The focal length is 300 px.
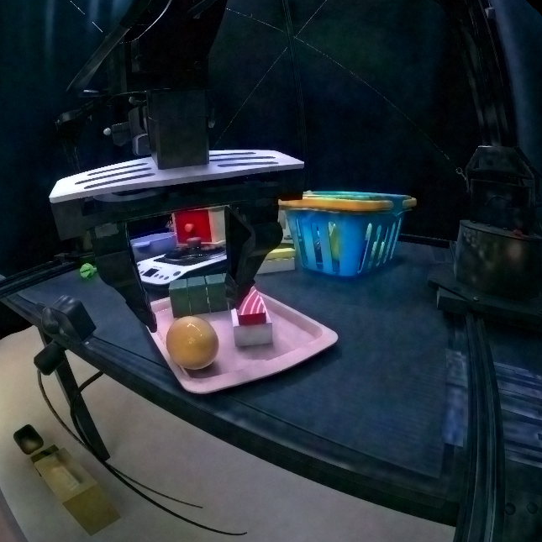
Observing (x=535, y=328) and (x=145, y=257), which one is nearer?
(x=535, y=328)

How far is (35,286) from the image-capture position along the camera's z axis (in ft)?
1.84

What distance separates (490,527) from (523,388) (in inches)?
6.38

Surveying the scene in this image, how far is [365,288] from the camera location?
42.7 centimetres

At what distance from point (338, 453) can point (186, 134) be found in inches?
7.82

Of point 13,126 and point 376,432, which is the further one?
point 13,126

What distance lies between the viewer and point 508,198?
0.961ft

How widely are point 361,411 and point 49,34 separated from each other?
130.7 centimetres

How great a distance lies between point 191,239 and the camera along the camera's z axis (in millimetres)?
520

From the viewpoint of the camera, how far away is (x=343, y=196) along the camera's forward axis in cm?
40.2

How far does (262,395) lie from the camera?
0.21 metres

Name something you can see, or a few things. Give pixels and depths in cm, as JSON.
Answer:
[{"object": "blue basket", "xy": [345, 208], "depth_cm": 39.2}, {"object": "egg", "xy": [202, 343], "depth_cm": 21.7}]

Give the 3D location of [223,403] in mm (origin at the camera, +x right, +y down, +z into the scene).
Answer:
(-33, 95, 200)

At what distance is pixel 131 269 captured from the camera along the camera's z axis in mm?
153

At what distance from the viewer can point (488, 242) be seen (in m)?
0.29

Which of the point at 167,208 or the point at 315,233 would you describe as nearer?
the point at 167,208

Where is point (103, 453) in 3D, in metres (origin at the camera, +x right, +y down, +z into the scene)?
(-0.625, 0.680, 0.863)

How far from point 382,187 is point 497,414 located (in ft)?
2.45
